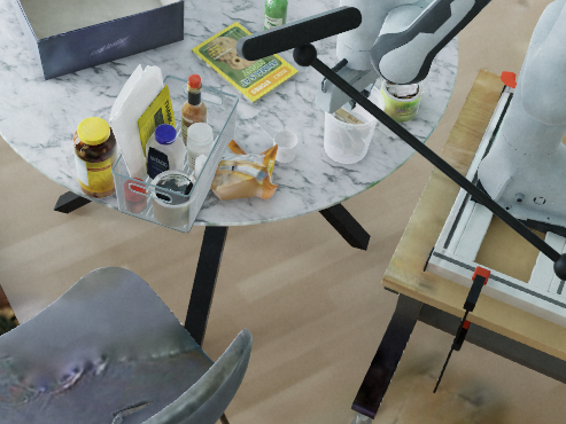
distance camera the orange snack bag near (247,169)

195cm

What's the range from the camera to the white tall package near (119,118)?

184cm

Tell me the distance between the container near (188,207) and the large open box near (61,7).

65cm

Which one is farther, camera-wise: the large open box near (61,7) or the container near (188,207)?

the large open box

